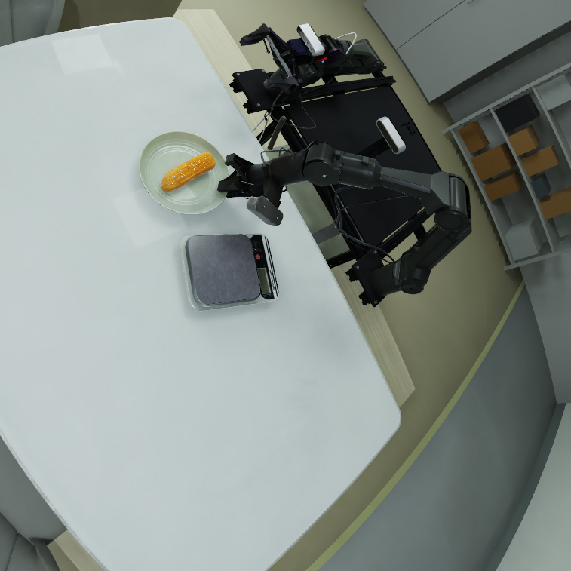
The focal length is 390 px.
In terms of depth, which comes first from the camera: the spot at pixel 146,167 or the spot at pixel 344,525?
The spot at pixel 146,167
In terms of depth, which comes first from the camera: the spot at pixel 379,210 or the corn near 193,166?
The corn near 193,166
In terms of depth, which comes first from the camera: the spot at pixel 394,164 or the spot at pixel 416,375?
The spot at pixel 394,164
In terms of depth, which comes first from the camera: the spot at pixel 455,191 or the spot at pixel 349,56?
The spot at pixel 455,191
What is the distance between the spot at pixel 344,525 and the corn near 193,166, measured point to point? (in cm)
About 179.1 centimetres
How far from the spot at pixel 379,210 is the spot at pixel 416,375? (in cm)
About 140.1 centimetres
